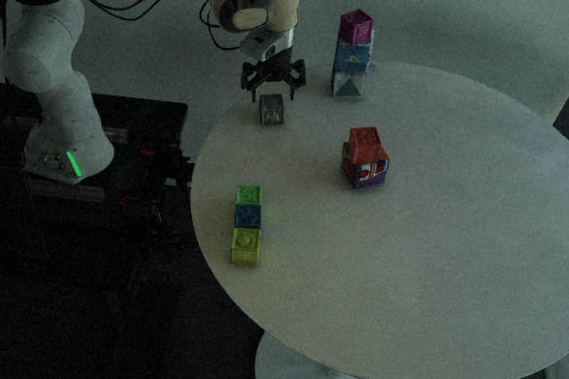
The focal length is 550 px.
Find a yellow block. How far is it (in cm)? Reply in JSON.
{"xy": [249, 242], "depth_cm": 109.3}
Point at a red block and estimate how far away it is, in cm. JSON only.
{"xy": [360, 145], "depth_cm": 114.2}
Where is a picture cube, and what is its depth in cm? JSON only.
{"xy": [365, 178], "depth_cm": 120.5}
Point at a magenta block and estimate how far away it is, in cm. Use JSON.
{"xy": [358, 19], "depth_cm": 128.5}
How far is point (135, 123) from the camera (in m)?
1.489
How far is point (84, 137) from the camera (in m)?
1.234
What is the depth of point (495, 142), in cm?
132.0
